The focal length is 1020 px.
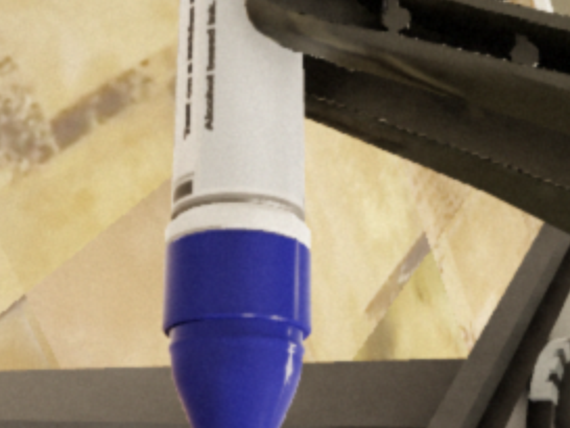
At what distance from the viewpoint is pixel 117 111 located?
1.425 m

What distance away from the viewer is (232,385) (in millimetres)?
99

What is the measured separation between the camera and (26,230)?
1264 mm

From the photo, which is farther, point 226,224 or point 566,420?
point 566,420

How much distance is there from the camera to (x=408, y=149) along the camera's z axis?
125 mm

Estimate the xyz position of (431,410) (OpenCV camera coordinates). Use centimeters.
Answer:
(5.4, 7.3, 38.7)

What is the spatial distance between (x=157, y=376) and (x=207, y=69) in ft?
1.311

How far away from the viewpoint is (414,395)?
0.400 m

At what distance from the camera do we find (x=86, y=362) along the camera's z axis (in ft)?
4.350

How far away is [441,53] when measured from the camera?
103mm

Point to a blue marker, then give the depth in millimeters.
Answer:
[253, 172], 105 millimeters

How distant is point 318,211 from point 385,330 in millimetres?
302

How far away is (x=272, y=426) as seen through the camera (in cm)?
10.1

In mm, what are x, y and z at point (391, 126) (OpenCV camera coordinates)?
(13, -10, 122)

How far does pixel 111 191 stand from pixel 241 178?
1315 mm

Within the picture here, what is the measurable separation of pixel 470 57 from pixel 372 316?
185.7 centimetres

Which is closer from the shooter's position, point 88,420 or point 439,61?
point 439,61

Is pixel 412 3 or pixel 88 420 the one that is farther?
pixel 88 420
